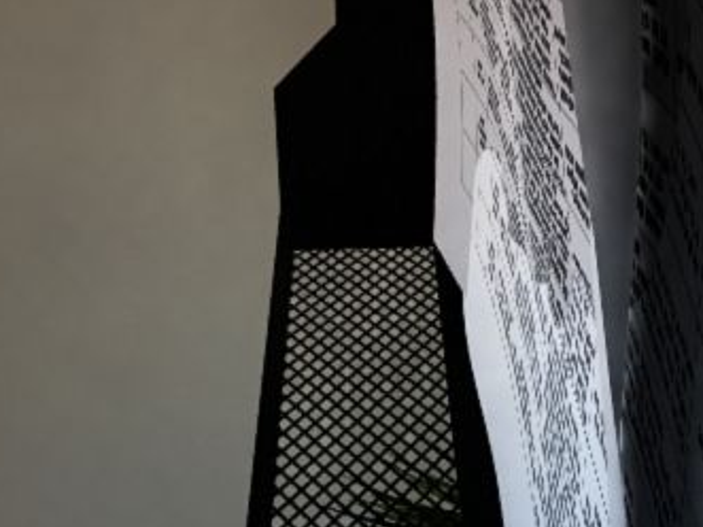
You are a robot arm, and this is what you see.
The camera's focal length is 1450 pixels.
farthest of pixel (213, 321) and pixel (595, 443)	pixel (213, 321)
closer to viewer pixel (495, 341) vs pixel (130, 494)	pixel (495, 341)
direct distance pixel (595, 443)–pixel (551, 462)	4.5 centimeters
depth to pixel (551, 462)	24.2 centimeters
camera-nearest of pixel (701, 394) and pixel (103, 485)	pixel (701, 394)
d(pixel (130, 494), pixel (213, 321))	9.1 centimeters
3D distance between pixel (495, 341) and pixel (103, 485)	34.8 centimeters
